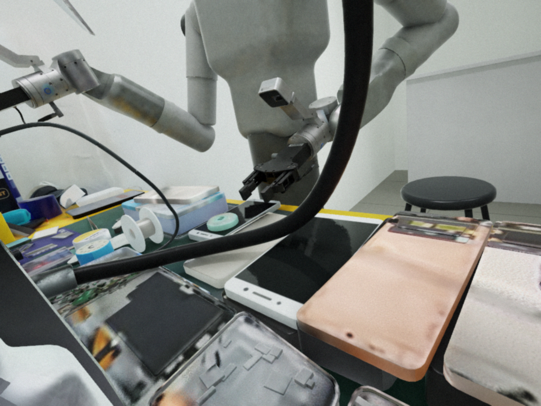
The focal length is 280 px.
Give me the range from the camera to the black stool at <440, 187>. In cm, please.

113.5 centimeters

Find the real distance, not the image one, between point <441, 3> and point <214, 255>. In cm, please.

65.0 centimeters

In this photo, does point <293, 5> lie less than 29 centimeters from the point the shot was taken from?

No

Of the two, point <441, 3> and point <227, 392>, which is closest to the camera?

Point <227, 392>

